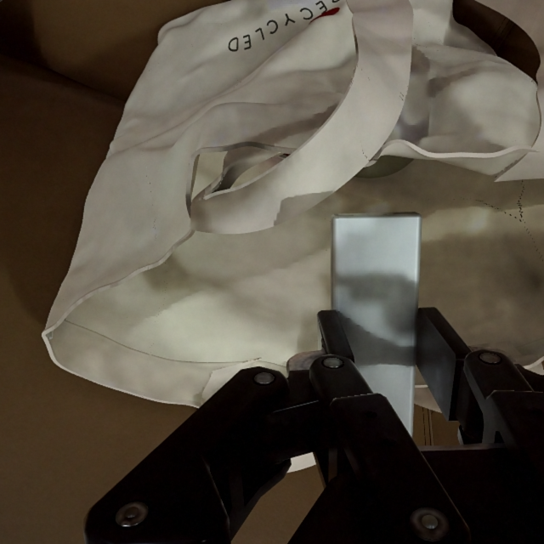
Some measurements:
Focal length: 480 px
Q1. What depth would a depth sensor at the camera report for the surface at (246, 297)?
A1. I'd say 34.4cm.

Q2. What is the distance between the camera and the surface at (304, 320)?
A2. I'd estimate 34.4cm.

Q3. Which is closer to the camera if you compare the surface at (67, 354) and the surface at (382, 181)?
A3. The nearer one is the surface at (67, 354).

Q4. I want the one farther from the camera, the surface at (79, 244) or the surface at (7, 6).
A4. My answer is the surface at (7, 6).

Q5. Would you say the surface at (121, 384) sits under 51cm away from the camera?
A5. yes

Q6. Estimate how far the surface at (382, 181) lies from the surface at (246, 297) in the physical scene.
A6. Best guess: 28.2cm.

